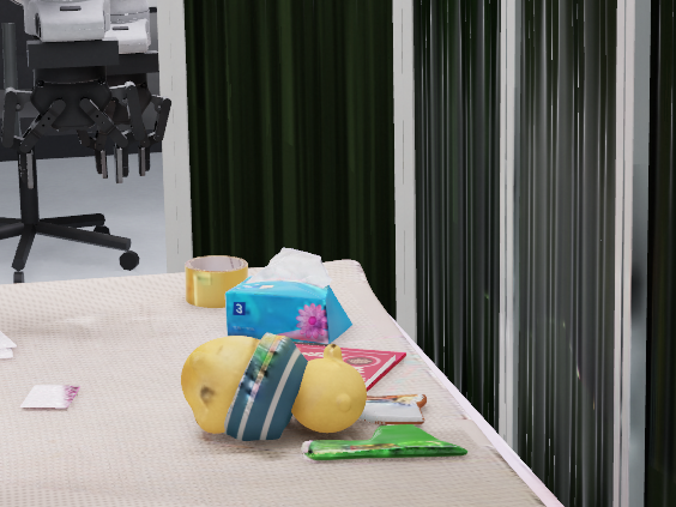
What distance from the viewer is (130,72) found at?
266.0 centimetres

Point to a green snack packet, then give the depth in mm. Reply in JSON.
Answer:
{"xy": [382, 447], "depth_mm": 2236}

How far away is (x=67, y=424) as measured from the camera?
7.761 ft

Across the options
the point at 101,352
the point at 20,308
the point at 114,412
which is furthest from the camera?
the point at 20,308

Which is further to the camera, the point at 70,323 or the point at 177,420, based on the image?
the point at 70,323

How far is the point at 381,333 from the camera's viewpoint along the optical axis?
8.892 ft

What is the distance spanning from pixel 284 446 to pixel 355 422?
0.364 ft

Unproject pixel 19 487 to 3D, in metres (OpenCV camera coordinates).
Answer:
(-0.331, 0.243, 2.167)

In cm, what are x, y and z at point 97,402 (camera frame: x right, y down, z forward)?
(-28.2, 17.4, 244.6)

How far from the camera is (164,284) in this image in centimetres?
297.9

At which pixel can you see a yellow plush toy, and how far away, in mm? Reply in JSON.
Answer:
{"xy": [284, 386], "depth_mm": 2274}

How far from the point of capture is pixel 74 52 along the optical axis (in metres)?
2.080

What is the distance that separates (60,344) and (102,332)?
7.2 centimetres

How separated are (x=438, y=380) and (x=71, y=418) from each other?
1.455ft

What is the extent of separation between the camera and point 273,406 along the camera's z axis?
2271 mm

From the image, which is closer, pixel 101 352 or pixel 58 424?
pixel 58 424

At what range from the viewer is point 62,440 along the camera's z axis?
2.312 meters

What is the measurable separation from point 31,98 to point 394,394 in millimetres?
587

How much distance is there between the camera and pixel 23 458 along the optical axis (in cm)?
225.5
